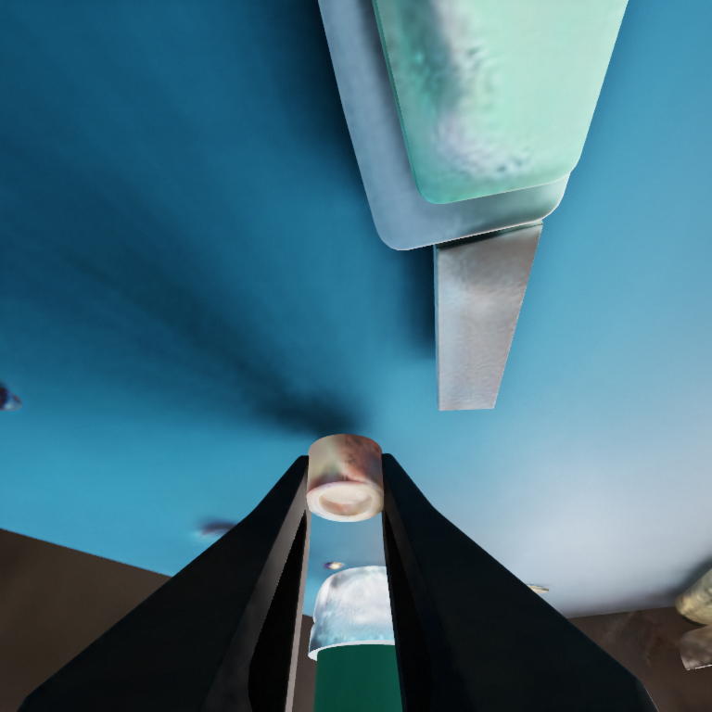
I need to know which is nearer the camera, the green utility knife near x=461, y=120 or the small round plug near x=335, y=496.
green utility knife
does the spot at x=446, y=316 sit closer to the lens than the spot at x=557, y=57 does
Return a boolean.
False
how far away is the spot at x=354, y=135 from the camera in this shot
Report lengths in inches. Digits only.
1.8
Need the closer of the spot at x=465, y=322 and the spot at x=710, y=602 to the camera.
spot at x=465, y=322
